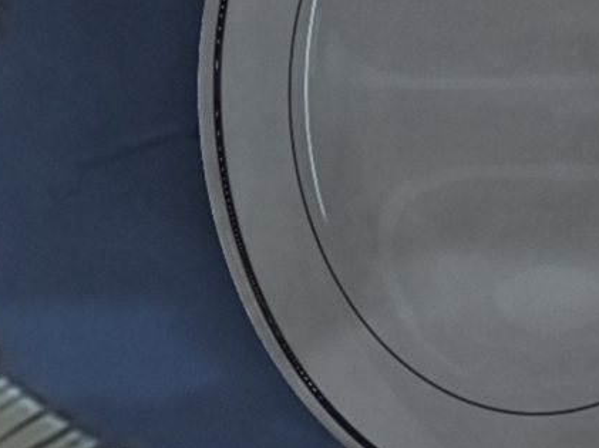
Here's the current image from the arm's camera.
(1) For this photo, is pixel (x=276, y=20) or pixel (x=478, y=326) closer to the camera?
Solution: pixel (x=276, y=20)
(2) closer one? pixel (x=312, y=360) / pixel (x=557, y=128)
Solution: pixel (x=312, y=360)
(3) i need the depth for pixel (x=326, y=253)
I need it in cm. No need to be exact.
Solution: 13 cm
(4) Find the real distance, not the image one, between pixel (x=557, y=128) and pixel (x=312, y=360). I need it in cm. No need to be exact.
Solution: 8 cm
